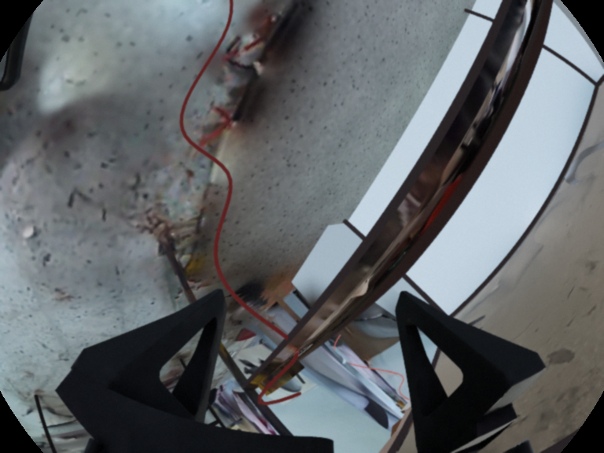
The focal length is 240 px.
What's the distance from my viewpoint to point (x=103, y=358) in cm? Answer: 4.1
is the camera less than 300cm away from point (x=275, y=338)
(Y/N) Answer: Y
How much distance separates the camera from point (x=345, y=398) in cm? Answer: 128.0
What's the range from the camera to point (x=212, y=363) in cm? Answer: 9.2
